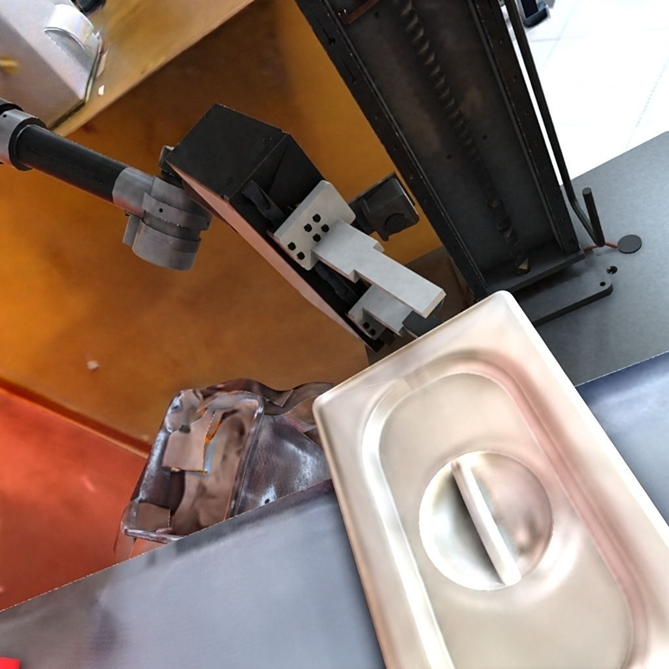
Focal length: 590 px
does the spot at pixel (85,195) sit further than 20 in away from the lens
(A) No (B) Yes
B

Now find how far the spot at pixel (549,609) is from the spot at pixel (19,347).
(A) 59.1 in (B) 38.9 in (C) 25.6 in
B

Compute the depth of the spot at pixel (287,7) in camera coordinates.
(A) 25.0 in (B) 37.8 in
A

